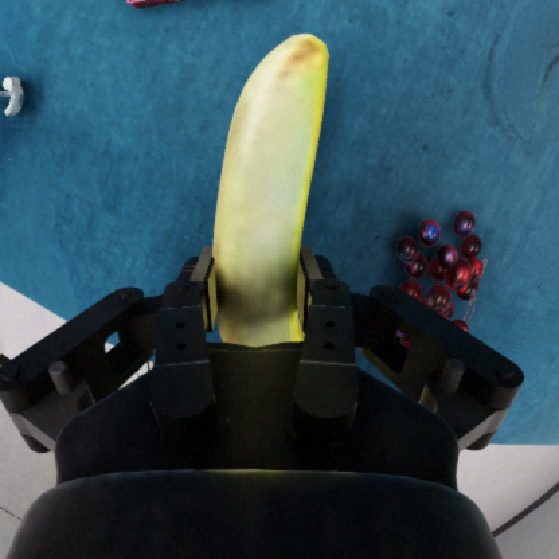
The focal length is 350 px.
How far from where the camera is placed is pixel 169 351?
3.00 inches

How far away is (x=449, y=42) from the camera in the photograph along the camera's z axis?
6.88 inches

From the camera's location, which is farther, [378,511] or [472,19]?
[472,19]

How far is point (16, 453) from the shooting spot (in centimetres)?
22.9

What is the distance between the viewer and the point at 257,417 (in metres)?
0.068

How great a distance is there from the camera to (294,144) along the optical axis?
114 millimetres

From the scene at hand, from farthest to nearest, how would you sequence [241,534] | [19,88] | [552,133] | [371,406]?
[552,133]
[19,88]
[371,406]
[241,534]

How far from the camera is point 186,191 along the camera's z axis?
21.8cm

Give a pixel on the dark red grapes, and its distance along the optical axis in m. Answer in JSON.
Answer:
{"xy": [461, 272], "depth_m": 0.213}

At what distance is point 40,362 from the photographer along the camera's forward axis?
7.4cm

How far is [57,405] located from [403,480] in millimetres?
78

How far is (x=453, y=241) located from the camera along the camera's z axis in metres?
0.242

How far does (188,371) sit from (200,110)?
17.8 cm

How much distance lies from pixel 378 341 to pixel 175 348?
0.222 feet

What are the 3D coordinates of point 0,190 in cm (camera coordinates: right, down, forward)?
(-21.9, -6.3, 20.8)

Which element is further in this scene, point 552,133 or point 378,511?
point 552,133

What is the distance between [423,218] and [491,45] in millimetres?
138

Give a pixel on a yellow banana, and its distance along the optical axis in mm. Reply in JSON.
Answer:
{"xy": [282, 132], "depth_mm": 111}

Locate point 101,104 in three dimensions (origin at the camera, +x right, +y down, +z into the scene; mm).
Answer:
(-116, -111, 186)
